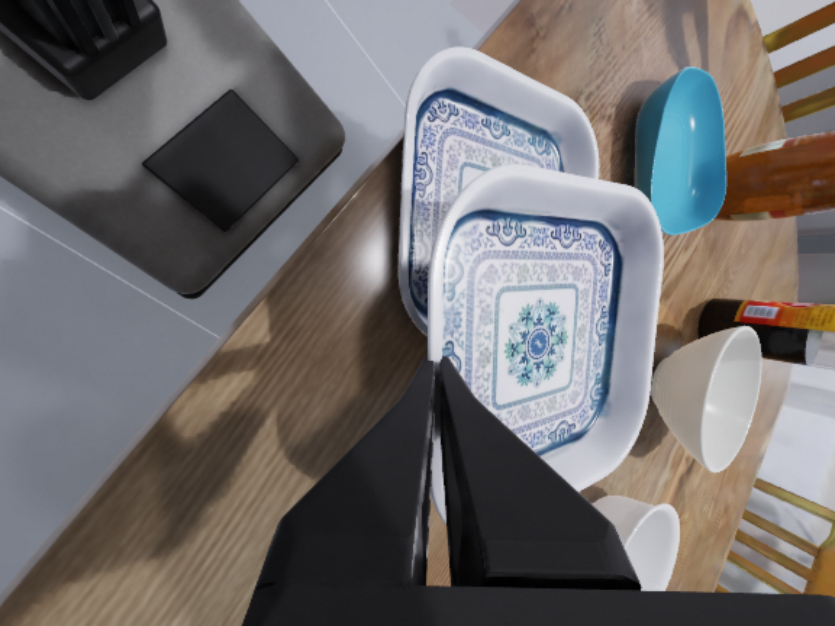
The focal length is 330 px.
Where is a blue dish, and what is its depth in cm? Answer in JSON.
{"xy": [698, 163], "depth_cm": 32.6}
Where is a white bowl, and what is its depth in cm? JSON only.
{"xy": [698, 403], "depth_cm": 28.5}
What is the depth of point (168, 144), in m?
0.54
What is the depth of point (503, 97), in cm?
18.8
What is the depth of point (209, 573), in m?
0.15
